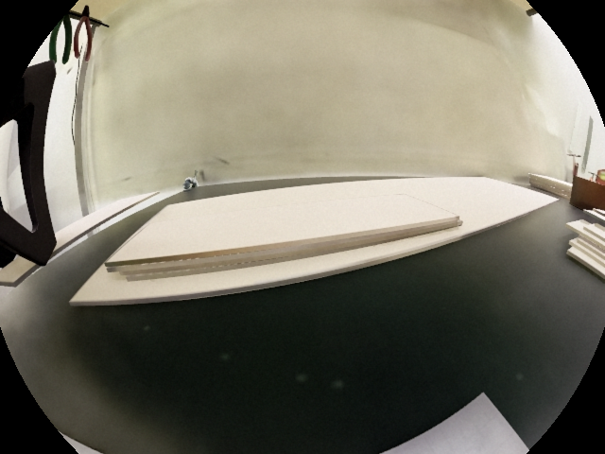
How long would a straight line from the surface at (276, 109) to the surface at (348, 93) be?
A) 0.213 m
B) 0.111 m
B
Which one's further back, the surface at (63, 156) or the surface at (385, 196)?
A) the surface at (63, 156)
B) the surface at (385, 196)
A
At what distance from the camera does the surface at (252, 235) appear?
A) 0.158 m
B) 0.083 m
B
